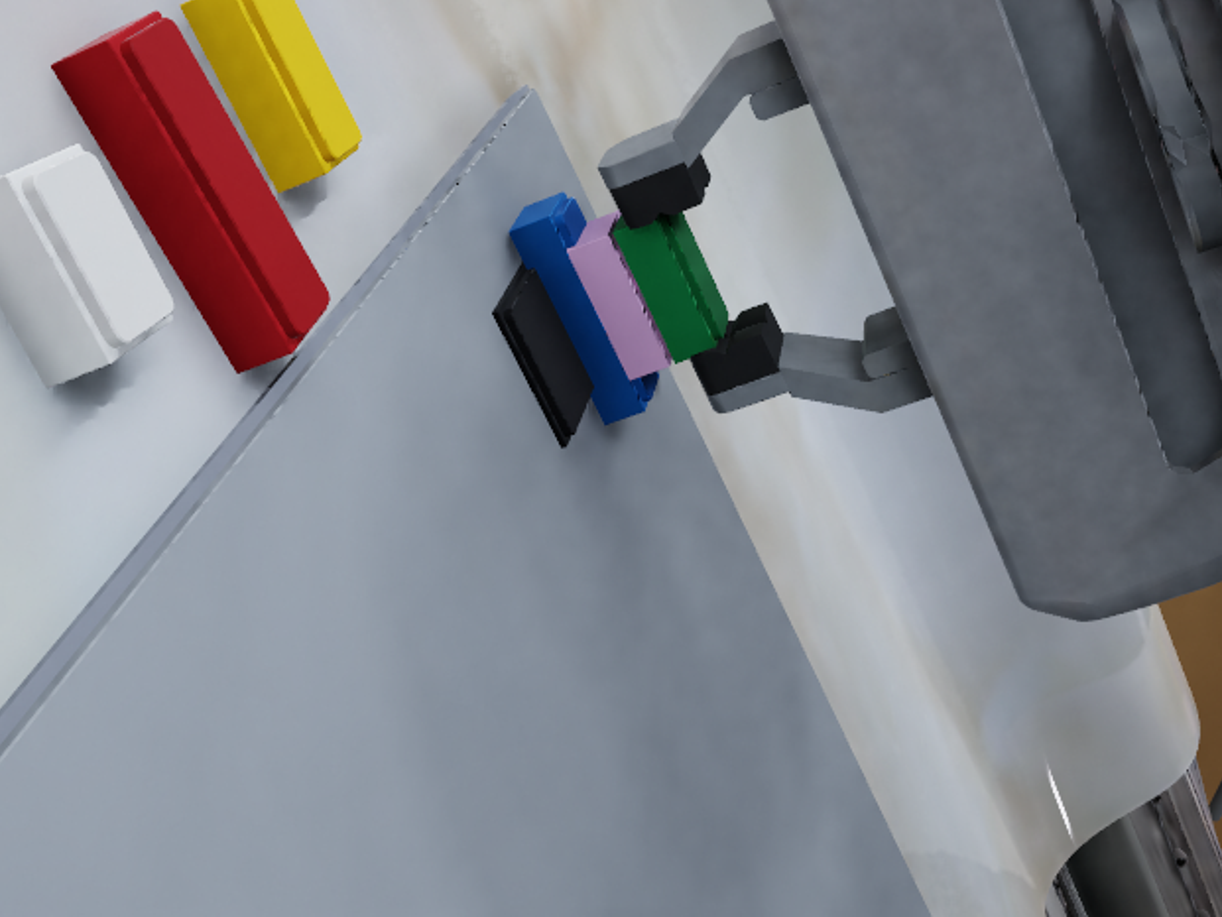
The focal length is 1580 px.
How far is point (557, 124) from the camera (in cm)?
39.7
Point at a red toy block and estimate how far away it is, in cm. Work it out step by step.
Pixel: (126, 75)
Edge pixels: (106, 33), (295, 348)
Size in pixels = √((295 − 106)² + (348 − 33)²) = 367 px
Physical size ≈ 4.8 cm
Depth = focal length × physical size ÷ size in pixels = 1580 × 4.8 ÷ 367 = 20.7 cm
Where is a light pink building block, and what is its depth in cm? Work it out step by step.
Pixel: (626, 305)
Edge pixels: (589, 220), (645, 374)
Size in pixels = √((645 − 589)² + (374 − 220)²) = 164 px
Physical size ≈ 3.5 cm
Depth = focal length × physical size ÷ size in pixels = 1580 × 3.5 ÷ 164 = 33.7 cm
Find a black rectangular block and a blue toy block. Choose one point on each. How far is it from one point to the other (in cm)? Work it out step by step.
Black rectangular block: pixel (532, 313), depth ≈ 31.9 cm
Blue toy block: pixel (571, 302), depth ≈ 33.2 cm
Offset across the image ≈ 0.7 cm
Depth offset = 33.2 − 31.9 = 1.3 cm
Distance = √(offset across the image² + depth offset²) = √(0.7² + 1.3²) = 1.5 cm
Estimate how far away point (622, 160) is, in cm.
31.6
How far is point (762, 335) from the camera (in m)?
0.329
